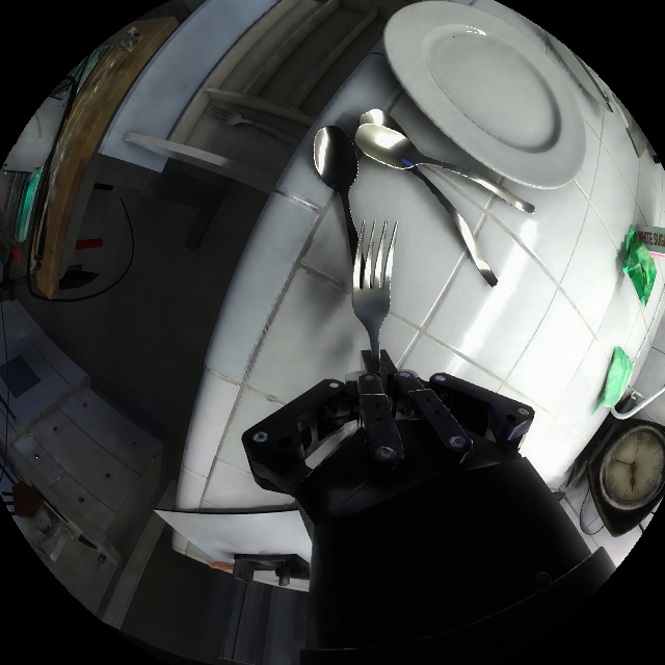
measured fingertip distance to the white plate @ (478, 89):
24.6 centimeters
